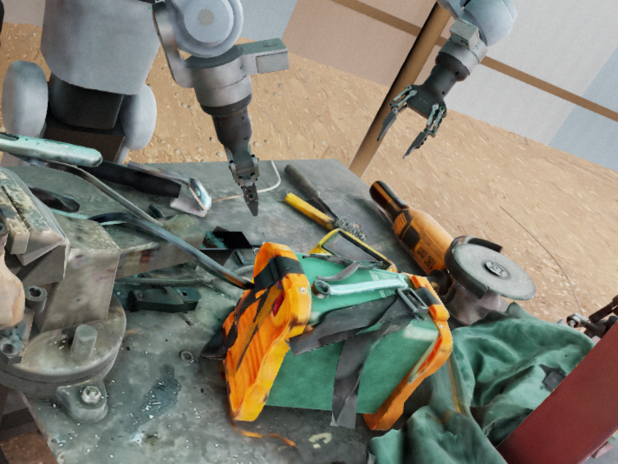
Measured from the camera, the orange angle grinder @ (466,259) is 47.7 inches away.
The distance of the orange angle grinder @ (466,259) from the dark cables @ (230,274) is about 23.7 inches.
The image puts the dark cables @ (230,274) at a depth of 30.2 inches.
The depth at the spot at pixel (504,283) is 46.7 inches.
